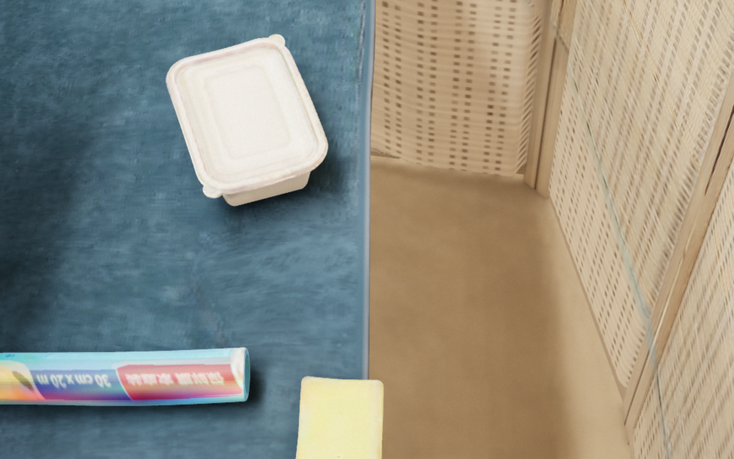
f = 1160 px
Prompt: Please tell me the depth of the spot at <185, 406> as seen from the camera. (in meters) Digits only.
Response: 0.98

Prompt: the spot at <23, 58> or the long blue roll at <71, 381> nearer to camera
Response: long blue roll at <71, 381>

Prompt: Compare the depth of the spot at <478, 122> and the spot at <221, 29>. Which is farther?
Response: spot at <478, 122>

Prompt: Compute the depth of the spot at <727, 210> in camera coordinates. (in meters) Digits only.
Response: 1.24

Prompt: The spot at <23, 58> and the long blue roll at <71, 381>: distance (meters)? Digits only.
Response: 0.45

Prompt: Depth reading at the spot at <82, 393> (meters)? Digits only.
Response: 0.96

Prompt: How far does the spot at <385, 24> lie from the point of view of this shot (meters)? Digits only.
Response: 1.84

